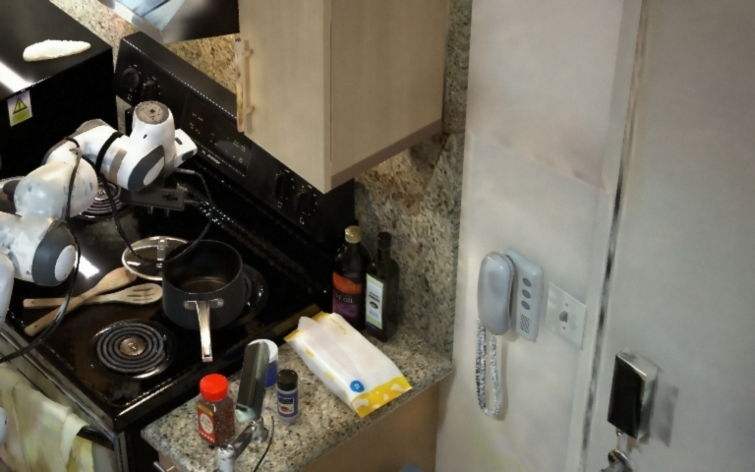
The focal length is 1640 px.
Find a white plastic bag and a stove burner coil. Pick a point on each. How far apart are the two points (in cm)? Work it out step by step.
White plastic bag: pixel (353, 354), depth ≈ 342.9 cm
Stove burner coil: pixel (133, 345), depth ≈ 342.5 cm
Gap in the image plane ≈ 46.0 cm
Depth gap = 342.9 − 342.5 = 0.4 cm
Straight-line distance = √(gap in the image plane² + depth gap²) = √(46.0² + 0.4²) = 46.0 cm
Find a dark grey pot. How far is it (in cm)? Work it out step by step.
Position in the image: (215, 270)
Edge pixels: (163, 302), (244, 299)
Span in the image = √((244 − 163)² + (302 − 299)²) = 81 px
Real span ≈ 17.1 cm
Depth = focal length × real span ÷ span in the image = 1640 × 17.1 ÷ 81 = 346.2 cm
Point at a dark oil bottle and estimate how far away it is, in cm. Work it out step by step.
Position in the image: (348, 260)
Edge pixels: (333, 283), (365, 286)
Span in the image = √((365 − 333)² + (286 − 283)²) = 32 px
Real span ≈ 7.1 cm
Depth = focal length × real span ÷ span in the image = 1640 × 7.1 ÷ 32 = 363.9 cm
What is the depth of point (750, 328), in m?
2.77
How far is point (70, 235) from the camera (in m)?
2.97
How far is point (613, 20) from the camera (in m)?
2.71
